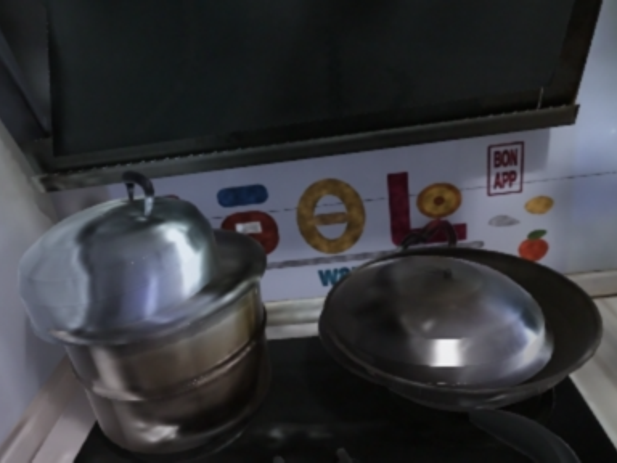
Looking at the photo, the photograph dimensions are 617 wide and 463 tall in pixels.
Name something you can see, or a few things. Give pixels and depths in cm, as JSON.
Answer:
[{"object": "steel steamer pot", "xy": [156, 405], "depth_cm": 64.6}, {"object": "metal wok", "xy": [567, 314], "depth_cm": 72.4}, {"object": "steel steamer lid", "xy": [102, 270], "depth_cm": 59.1}]

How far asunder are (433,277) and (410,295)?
0.164 feet

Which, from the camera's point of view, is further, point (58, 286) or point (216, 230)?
point (216, 230)

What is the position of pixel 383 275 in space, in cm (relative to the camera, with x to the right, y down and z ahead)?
(10.5, 6.3, 73.5)

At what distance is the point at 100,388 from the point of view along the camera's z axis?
0.648 m

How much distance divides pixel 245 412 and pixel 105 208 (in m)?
0.351

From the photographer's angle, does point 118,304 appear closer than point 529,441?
No

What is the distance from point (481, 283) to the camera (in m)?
0.696

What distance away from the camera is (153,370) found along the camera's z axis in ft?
2.031

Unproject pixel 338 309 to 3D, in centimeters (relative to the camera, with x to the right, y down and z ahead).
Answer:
(4.1, 10.9, 71.8)

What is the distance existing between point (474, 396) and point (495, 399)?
0.089ft

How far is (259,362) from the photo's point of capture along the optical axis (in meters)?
0.738

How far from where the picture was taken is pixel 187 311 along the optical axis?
2.038 feet

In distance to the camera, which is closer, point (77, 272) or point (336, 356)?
point (77, 272)

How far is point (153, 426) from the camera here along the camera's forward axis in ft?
2.164

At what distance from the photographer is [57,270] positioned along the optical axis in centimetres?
60.1

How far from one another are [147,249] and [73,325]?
0.417 feet

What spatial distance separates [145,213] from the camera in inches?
26.13
